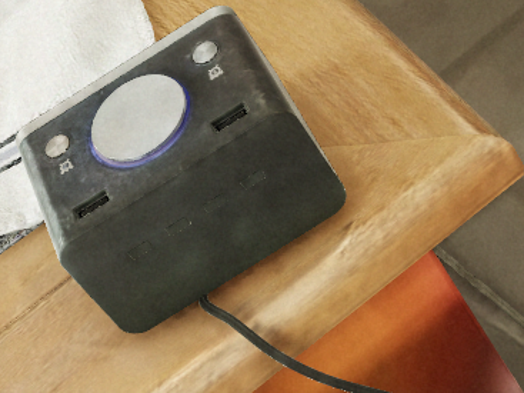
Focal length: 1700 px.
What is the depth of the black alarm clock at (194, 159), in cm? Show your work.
True span ≈ 9.9 cm
Edges: (54, 247), (292, 98)
Span in pixels = √((292 - 54)² + (247 - 98)²) = 281 px
Distance = focal length × true span / span in pixels = 1700 × 9.9 / 281 = 59.9 cm
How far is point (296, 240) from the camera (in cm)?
64.5
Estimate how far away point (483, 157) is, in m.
0.639
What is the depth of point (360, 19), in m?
0.706
